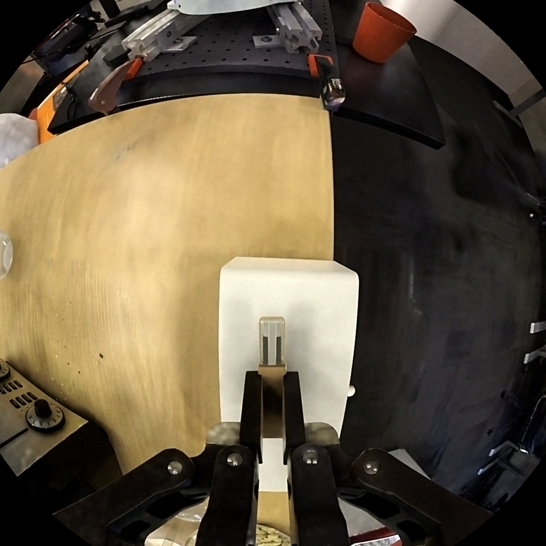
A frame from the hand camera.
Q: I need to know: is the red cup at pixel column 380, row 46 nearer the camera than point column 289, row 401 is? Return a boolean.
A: False
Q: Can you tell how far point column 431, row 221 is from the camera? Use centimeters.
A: 94.7 centimeters.
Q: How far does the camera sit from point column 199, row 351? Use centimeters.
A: 17.0 centimeters.
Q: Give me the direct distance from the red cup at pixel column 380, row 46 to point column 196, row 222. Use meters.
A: 0.330 meters.
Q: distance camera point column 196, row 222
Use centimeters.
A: 17.3 centimeters.
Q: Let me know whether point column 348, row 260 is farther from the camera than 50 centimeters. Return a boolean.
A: True
